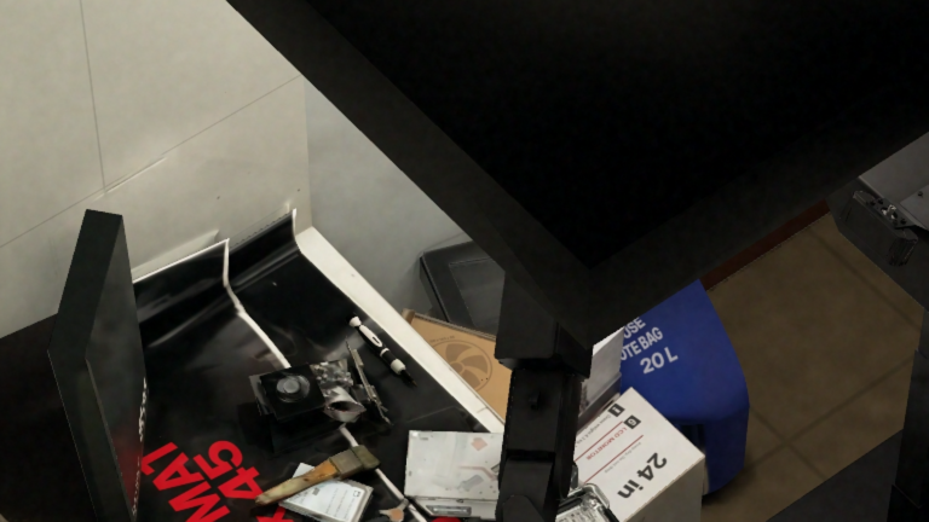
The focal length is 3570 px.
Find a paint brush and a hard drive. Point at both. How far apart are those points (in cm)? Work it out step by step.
Paint brush: pixel (334, 469), depth ≈ 442.9 cm
Hard drive: pixel (313, 500), depth ≈ 441.4 cm
Gap in the image plane ≈ 4.5 cm
Depth gap = 442.9 - 441.4 = 1.5 cm
Straight-line distance = √(gap in the image plane² + depth gap²) = √(4.5² + 1.5²) = 4.7 cm
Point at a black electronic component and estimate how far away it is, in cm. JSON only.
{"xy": [293, 390], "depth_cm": 446.3}
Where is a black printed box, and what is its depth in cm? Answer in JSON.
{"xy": [111, 338], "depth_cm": 422.6}
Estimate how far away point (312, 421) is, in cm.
446.8
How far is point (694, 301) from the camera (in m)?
5.266
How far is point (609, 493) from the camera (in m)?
4.914
